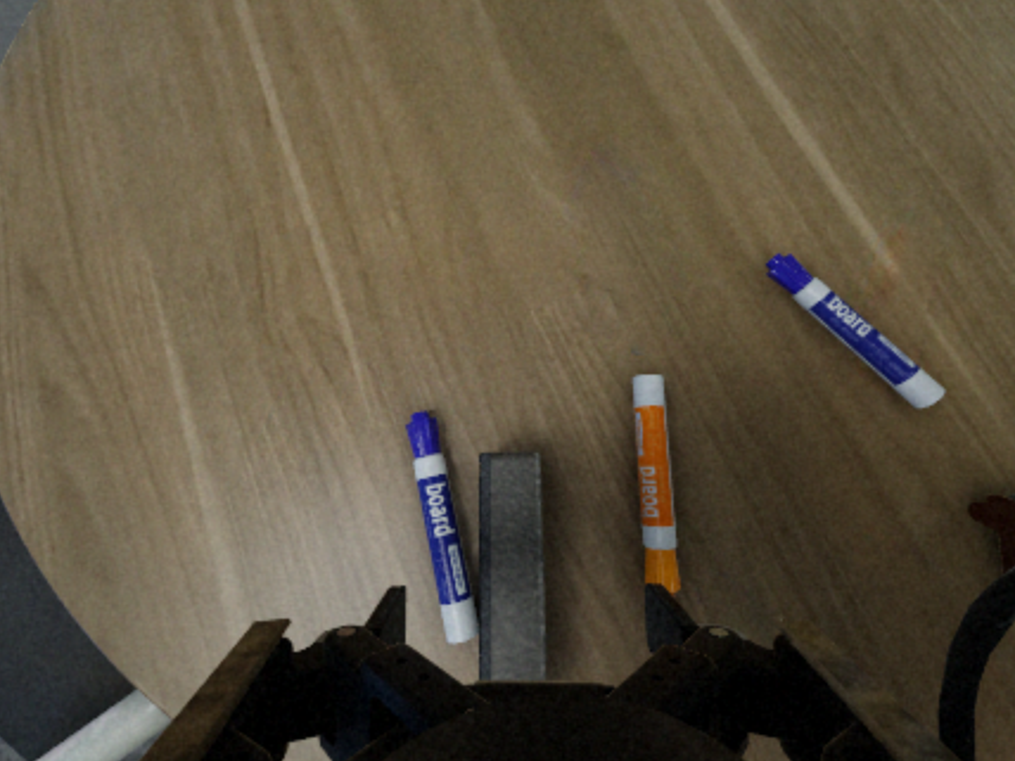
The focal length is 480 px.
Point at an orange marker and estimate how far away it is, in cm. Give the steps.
Location: (650, 385)
Edge pixels: (646, 375), (660, 549)
Size in pixels = √((660 − 646)² + (549 − 375)²) = 175 px
Physical size ≈ 9.4 cm
Distance from the camera = focal length × physical size ÷ size in pixels = 480 × 9.4 ÷ 175 = 25.8 cm
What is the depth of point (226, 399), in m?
0.29
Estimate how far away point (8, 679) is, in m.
0.48
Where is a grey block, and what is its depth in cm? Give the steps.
Location: (508, 636)
Edge pixels: (479, 565), (542, 565)
Size in pixels = 542 − 479 = 63 px
Physical size ≈ 2.9 cm
Distance from the camera = focal length × physical size ÷ size in pixels = 480 × 2.9 ÷ 63 = 22.1 cm
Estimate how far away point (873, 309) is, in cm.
30.6
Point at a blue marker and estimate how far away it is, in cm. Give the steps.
Location: (451, 553)
Edge pixels: (427, 455), (464, 642)
Size in pixels = √((464 − 427)² + (642 − 455)²) = 191 px
Physical size ≈ 9.5 cm
Distance from the camera = focal length × physical size ÷ size in pixels = 480 × 9.5 ÷ 191 = 23.9 cm
